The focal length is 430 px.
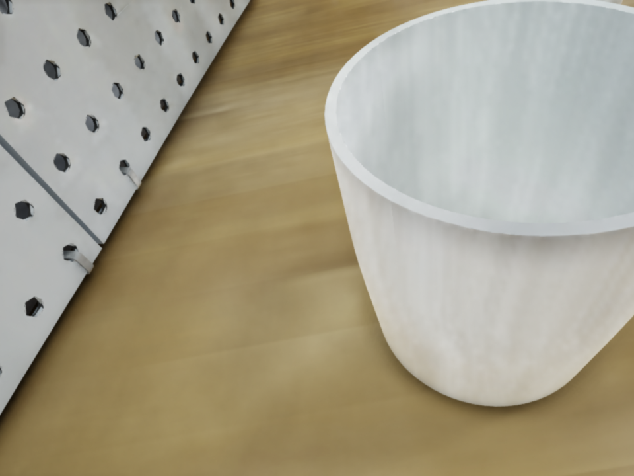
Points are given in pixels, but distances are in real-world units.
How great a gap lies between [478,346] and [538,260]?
33 millimetres

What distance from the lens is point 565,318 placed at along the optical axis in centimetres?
7.8

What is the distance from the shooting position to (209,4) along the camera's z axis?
28.9cm

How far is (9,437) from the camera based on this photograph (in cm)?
15.2

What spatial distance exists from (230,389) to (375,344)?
51 mm

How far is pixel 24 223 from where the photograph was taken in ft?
0.53

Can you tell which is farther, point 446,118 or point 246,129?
point 246,129

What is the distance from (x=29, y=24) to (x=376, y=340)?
0.561ft

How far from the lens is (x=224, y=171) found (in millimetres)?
222

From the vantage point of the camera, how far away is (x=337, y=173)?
0.294 feet

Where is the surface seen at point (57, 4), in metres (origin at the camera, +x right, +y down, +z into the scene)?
(-0.103, -0.093, 0.178)

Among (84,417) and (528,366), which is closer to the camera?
(528,366)

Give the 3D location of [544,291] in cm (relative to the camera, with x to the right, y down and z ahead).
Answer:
(3.8, 0.9, 7.2)

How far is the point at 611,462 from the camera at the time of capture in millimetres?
111

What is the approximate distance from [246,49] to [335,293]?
0.21m

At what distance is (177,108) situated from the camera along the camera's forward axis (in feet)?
0.84

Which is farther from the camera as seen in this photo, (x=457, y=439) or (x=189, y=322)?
(x=189, y=322)
